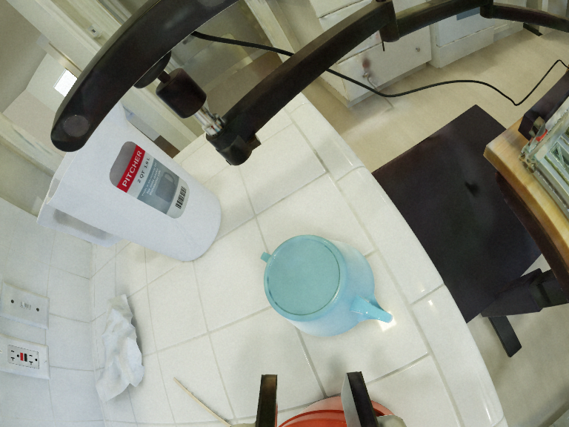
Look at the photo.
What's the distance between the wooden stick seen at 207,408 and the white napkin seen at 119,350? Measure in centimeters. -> 17.4cm.
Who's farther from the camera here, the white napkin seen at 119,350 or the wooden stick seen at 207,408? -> The white napkin.
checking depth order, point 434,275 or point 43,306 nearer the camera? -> Point 434,275.
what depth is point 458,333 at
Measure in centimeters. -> 15.7cm.
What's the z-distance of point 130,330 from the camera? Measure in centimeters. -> 30.1cm.
